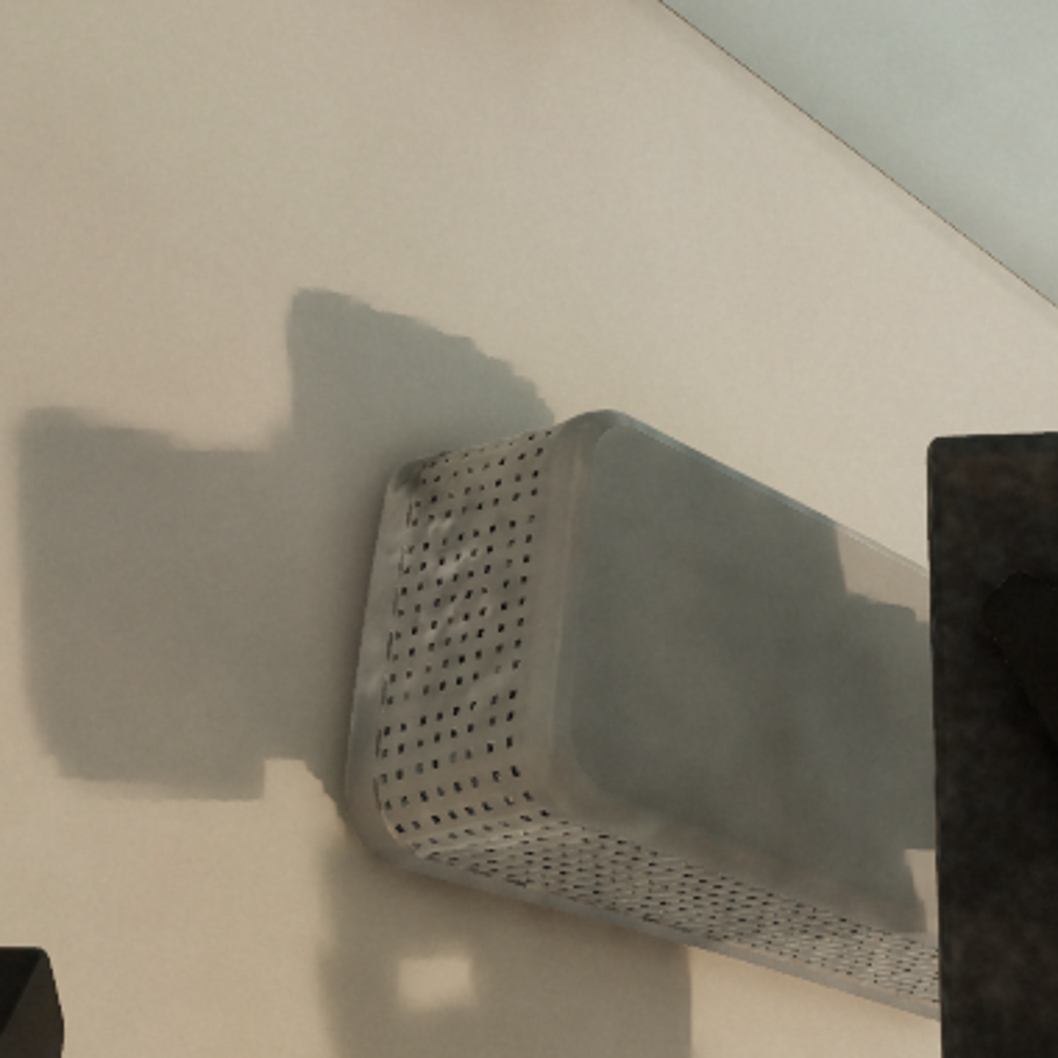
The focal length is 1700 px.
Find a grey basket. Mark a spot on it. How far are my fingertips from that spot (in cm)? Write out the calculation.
Where the fingertips would meet: at (590, 993), depth: about 13.4 cm
Grey basket: at (800, 716), depth: about 37.8 cm
Ahead = object depth - fingertip depth = 37.8 - 13.4 = 24.4 cm
Right of the fingertips: about 4.7 cm
Down from the fingertips: about 0.9 cm
Total distance = sqrt(ahead^2 + right^2 + down^2) = sqrt(24.4^2 + 4.7^2 + 0.9^2) = 24.9 cm
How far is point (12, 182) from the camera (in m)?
0.348
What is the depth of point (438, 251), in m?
0.427
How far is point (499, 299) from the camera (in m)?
0.438
